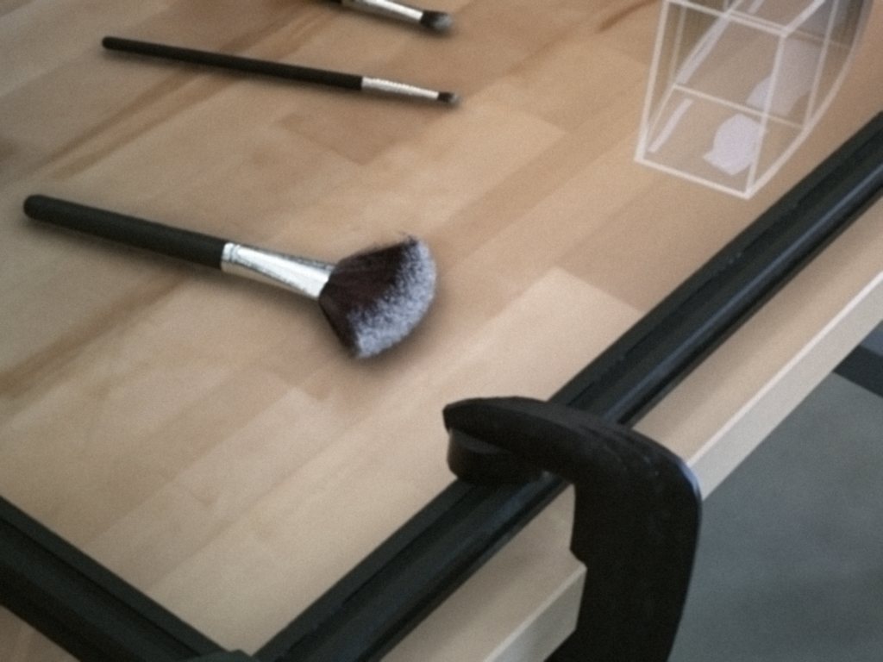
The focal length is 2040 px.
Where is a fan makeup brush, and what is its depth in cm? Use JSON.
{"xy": [350, 297], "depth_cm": 70.0}
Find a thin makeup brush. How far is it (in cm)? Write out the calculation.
Location: (244, 65)
Edges: (101, 41), (461, 99)
Size in the image = sqrt((461 - 101)^2 + (99 - 41)^2) = 365 px
Physical size ≈ 14.8 cm
Distance = focal length * physical size / size in the image = 2040 * 14.8 / 365 = 82.7 cm
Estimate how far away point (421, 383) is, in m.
0.696
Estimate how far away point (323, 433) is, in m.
0.673
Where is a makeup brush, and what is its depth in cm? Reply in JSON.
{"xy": [411, 13], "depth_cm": 86.5}
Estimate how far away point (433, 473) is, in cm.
66.3
